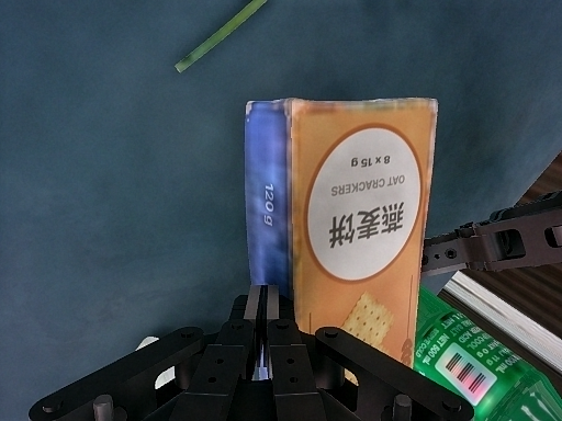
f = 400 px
pre-approach fingertip alignment for the spot at pixel x=355, y=281: right: 0.046 m, up: 0.008 m
wrist-cam TCP alignment to the spot at pixel x=413, y=136: right: 0.076 m, up: 0.080 m
the spot at pixel x=418, y=201 left-right offset from the gripper axis: right: 0.084 m
depth reading for the spot at pixel x=418, y=201: 0.221 m
EE-frame vertical error the spot at pixel x=418, y=201: up: 0.045 m
